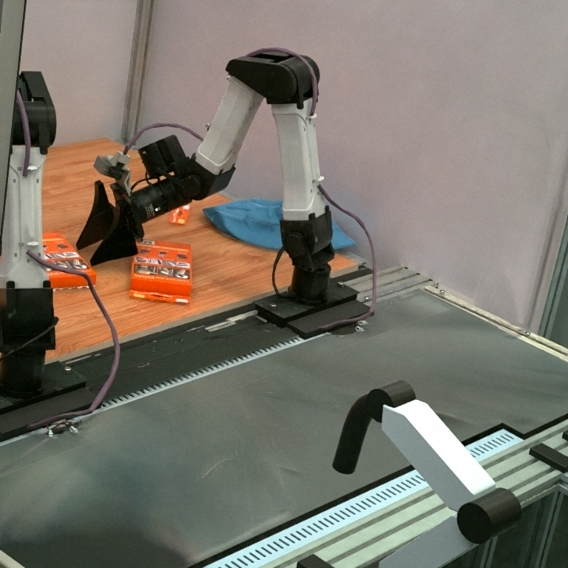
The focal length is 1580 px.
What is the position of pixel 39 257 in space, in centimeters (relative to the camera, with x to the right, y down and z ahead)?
(-33.7, -3.6, 217.7)

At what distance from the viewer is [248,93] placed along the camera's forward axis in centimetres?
256.8

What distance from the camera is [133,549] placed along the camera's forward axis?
1.944 m

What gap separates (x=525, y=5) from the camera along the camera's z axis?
2625 millimetres

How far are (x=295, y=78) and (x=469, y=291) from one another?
56.1 centimetres

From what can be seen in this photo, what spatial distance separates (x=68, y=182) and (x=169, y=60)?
0.369 m

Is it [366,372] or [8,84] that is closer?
[8,84]

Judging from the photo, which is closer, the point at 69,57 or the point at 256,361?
the point at 256,361

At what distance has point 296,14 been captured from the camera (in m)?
2.967

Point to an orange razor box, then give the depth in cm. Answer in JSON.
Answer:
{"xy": [174, 262], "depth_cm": 271.0}

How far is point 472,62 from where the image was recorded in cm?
272.0

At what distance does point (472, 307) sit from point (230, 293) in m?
0.437

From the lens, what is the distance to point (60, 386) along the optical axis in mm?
2245

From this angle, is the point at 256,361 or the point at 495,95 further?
the point at 495,95

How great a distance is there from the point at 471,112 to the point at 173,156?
523 mm

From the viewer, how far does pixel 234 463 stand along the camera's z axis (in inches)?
85.40

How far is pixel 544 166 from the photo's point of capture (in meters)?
2.664

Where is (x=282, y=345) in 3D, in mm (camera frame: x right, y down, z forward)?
(-3, 99, 2531)
